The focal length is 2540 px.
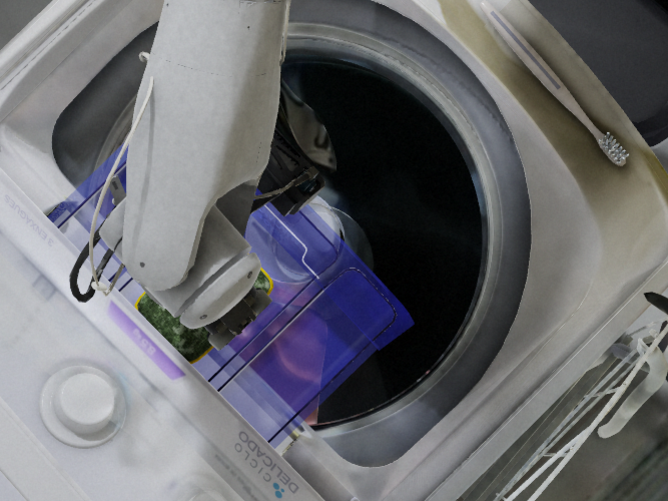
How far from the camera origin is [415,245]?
8.349 ft

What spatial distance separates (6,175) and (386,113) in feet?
1.821

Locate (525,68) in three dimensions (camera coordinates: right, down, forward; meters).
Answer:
(0.164, -0.156, 2.176)

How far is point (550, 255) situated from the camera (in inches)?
86.29

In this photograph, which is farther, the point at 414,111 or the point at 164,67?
the point at 414,111

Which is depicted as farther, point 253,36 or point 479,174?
point 479,174

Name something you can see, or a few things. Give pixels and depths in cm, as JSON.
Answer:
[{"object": "white folded drying rack", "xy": [652, 360], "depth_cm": 209.6}, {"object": "beige printed cloth", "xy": [306, 119], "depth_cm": 243.6}, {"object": "white toothbrush", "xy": [512, 41], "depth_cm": 217.0}]

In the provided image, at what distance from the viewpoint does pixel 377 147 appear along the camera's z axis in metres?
2.541

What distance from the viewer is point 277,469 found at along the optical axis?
2078mm

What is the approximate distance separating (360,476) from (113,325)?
262 mm

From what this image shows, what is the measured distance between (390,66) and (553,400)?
36.4 cm

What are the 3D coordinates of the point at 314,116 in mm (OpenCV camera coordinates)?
(-18, -128, 2439)

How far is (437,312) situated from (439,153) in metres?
0.160

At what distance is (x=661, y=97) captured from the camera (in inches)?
110.46

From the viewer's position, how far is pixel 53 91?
2.187 metres

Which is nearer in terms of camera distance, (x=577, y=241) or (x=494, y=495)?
(x=577, y=241)

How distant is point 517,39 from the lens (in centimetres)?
217.0

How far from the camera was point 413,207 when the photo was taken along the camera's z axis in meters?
2.540
